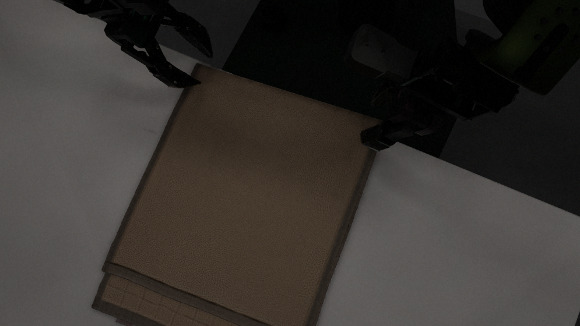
I need to know if the point at 496,38 is closer than 80 centimeters to the camera.
Options: Yes | No
No
Straight-line distance, the point at 496,38 to the point at 323,287?
Options: 123.6 centimeters | 196.4 centimeters | 312.1 centimeters
123.6 centimeters
Please report the distance between the lens and the point at 95,64.
Options: 51.8 centimeters | 28.6 centimeters | 169.6 centimeters | 93.7 centimeters
93.7 centimeters
camera to the point at 170,161 distance pls
Options: 51.4 centimeters | 30.6 centimeters | 86.6 centimeters
86.6 centimeters
So which is further, the point at 395,121 or the point at 370,186?
Options: the point at 370,186 | the point at 395,121
the point at 370,186
In terms of depth, which comes first from the camera: the point at 323,287 or the point at 4,71?
Options: the point at 4,71 | the point at 323,287
the point at 323,287
